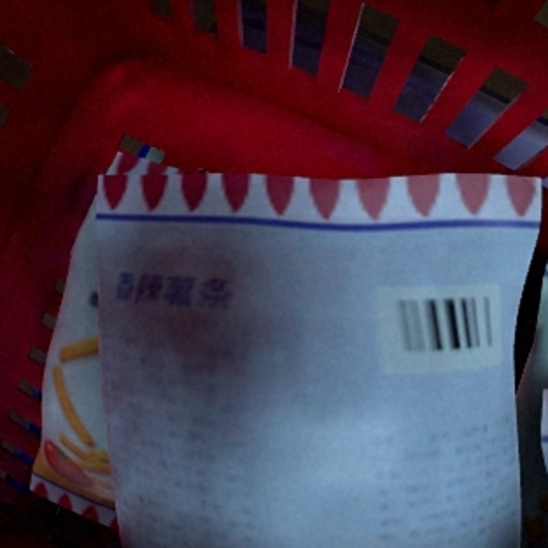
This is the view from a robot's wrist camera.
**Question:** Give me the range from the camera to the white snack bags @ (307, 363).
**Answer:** 8.9 cm

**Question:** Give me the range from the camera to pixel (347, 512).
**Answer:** 8.3 cm

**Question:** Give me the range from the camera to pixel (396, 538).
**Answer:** 8.2 cm

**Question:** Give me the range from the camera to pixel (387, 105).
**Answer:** 10.7 cm

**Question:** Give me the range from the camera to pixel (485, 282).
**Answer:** 9.6 cm

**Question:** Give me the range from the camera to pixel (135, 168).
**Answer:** 13.0 cm

